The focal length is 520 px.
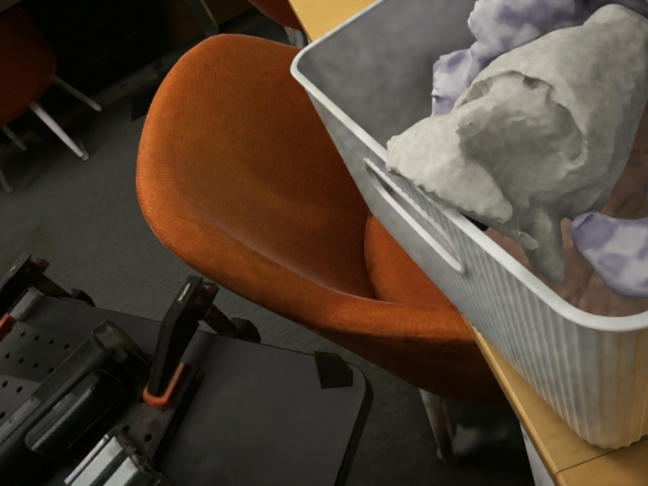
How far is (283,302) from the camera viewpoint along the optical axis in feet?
1.773

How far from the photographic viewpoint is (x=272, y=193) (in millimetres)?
761

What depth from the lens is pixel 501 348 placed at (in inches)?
13.07

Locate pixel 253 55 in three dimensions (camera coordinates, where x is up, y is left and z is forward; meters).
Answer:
(0.292, 0.110, 0.808)

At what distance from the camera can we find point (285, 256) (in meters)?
0.658

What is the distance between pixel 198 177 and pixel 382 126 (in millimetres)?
291

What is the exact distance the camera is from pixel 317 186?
85.0cm

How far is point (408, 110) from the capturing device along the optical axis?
44.0 cm

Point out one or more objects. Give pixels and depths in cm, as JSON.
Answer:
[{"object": "crumpled white cloth", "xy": [523, 170], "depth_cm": 23.2}]

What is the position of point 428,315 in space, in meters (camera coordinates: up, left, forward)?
(-0.070, -0.099, 0.502)

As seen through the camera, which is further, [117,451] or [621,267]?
[117,451]

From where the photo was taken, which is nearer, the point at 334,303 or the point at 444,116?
the point at 444,116

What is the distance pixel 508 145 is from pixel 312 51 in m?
0.200

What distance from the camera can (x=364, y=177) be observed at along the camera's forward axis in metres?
0.378

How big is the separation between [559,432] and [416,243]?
14.2 cm

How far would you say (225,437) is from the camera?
387mm

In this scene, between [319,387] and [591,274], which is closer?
[591,274]

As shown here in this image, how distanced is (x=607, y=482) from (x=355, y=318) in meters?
0.272
